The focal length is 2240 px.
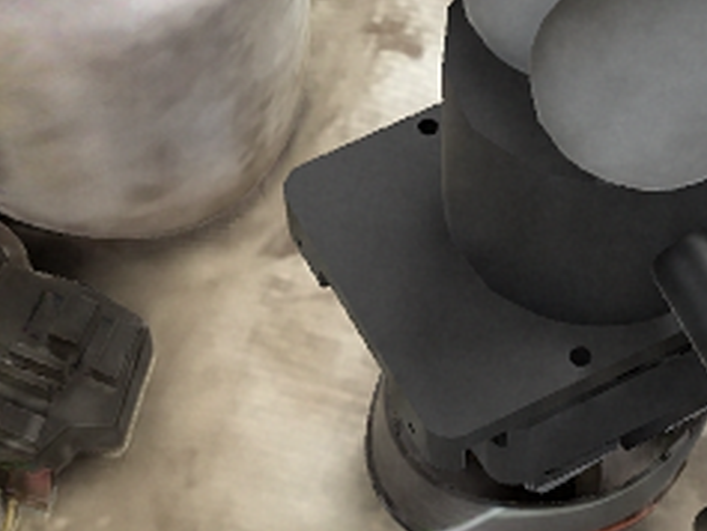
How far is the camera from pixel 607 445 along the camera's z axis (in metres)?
0.421

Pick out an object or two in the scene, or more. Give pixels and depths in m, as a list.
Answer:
- white plastic container [43,129]: 0.503 m

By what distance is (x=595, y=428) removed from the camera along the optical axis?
415mm

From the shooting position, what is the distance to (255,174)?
0.548 meters

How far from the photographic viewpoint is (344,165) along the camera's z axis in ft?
1.383

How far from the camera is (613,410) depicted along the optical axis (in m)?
0.414

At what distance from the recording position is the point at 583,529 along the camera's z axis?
0.496 metres

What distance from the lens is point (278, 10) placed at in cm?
51.2

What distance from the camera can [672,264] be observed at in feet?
1.246
